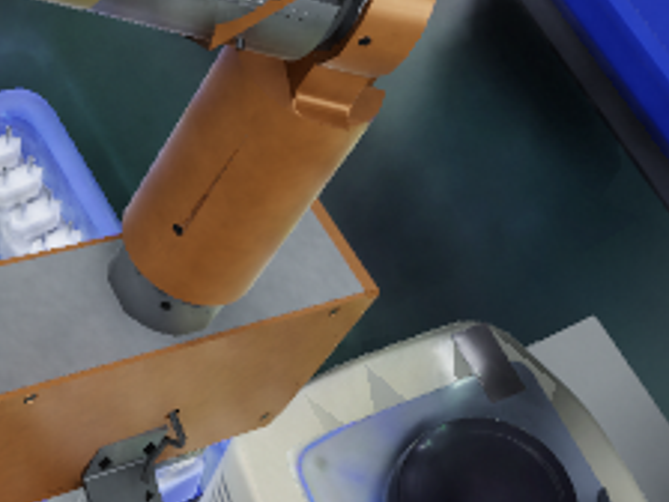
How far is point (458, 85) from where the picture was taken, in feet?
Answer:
4.4 feet.
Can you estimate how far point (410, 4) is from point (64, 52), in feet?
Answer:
2.9 feet.
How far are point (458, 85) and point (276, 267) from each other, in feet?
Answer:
2.6 feet.
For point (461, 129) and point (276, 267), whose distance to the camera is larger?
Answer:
Point (461, 129).
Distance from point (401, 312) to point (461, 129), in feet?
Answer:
0.5 feet.
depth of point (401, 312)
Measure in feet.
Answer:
4.0 feet.
